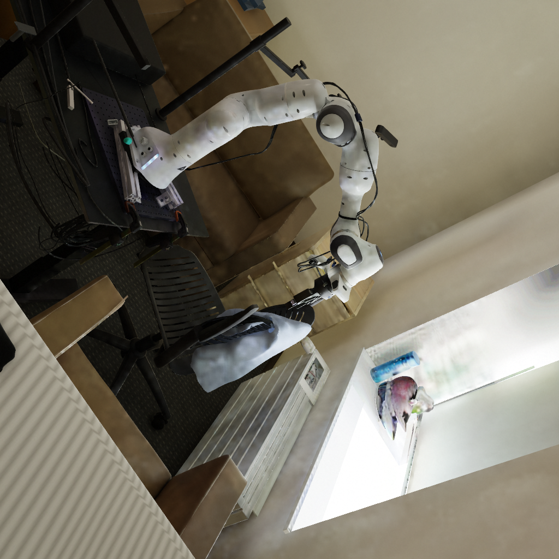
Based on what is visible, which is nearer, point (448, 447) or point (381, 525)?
point (381, 525)

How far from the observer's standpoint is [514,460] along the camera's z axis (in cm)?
169.4

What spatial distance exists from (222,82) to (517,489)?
254.4 cm

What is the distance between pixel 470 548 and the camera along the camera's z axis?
1492 millimetres

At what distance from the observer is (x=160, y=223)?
2218 mm

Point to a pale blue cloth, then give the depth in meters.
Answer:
(245, 357), 2.342 meters

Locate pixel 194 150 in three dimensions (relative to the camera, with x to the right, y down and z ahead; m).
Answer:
(-0.263, -0.396, 2.066)

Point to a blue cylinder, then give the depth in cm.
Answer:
(413, 358), 293.1 cm

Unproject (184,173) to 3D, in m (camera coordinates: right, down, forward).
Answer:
(-0.353, -0.394, 2.502)

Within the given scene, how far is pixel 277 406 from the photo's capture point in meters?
2.664

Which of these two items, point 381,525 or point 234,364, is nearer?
point 381,525

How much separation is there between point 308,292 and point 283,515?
70.8 cm

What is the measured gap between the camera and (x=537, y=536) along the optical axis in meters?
1.408

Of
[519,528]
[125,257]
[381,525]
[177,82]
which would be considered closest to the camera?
[519,528]

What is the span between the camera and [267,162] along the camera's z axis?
3.549m

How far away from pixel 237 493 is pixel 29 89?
7.167ft

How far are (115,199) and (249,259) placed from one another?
1206mm

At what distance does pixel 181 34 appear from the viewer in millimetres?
3401

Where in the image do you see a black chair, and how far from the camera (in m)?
(168, 344), 2.421 m

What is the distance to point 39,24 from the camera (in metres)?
2.139
